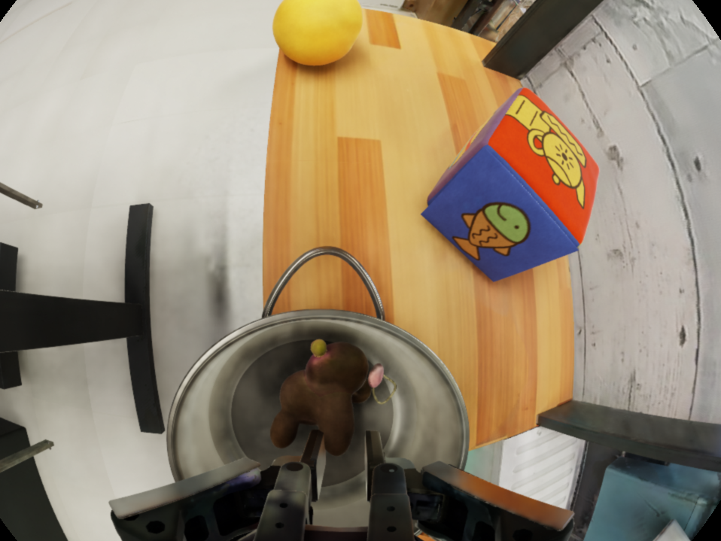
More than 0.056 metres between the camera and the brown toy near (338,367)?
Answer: Yes
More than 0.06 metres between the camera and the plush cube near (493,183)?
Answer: Yes
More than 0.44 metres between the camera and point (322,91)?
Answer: No
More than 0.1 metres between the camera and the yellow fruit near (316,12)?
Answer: Yes
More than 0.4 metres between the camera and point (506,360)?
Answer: No
